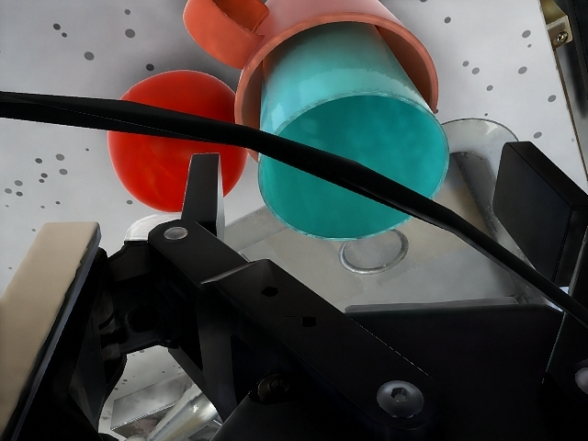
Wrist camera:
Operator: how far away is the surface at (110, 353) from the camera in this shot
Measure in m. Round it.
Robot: Depth: 0.11m.
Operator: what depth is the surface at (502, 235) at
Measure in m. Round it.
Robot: Its depth is about 0.34m.
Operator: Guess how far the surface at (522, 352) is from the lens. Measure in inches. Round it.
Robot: 3in or so.
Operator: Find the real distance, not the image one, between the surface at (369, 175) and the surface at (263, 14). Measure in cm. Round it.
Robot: Estimated: 13cm.
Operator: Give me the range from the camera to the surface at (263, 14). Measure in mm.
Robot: 176mm, roughly.
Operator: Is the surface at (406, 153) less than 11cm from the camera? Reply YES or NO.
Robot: NO
